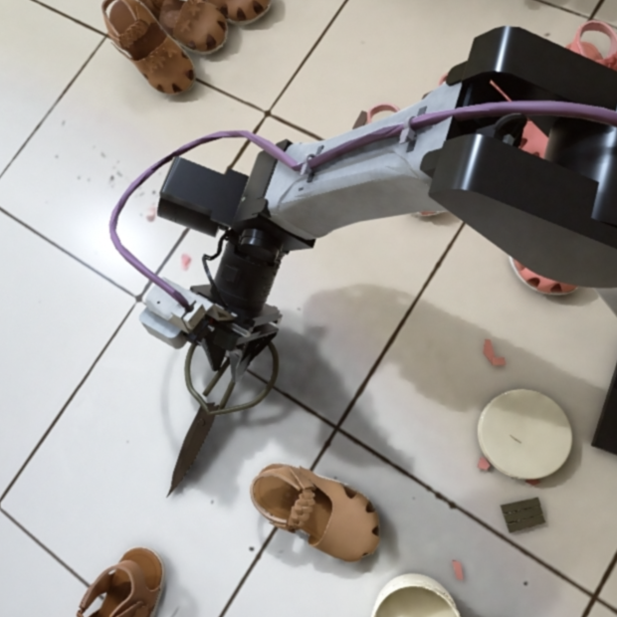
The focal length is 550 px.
- Let me know the depth of the small dark rectangular block at (524, 516).
- About 55.9 cm
- Along the viewing direction, how far away is the spot at (557, 233)?
- About 26.3 cm
- The thick white round disc at (533, 437) and the spot at (155, 30): which one is nearer to the camera?
- The thick white round disc at (533, 437)
- Which one's nearer, the scissors at (198, 427) or the spot at (164, 99)?
- The scissors at (198, 427)
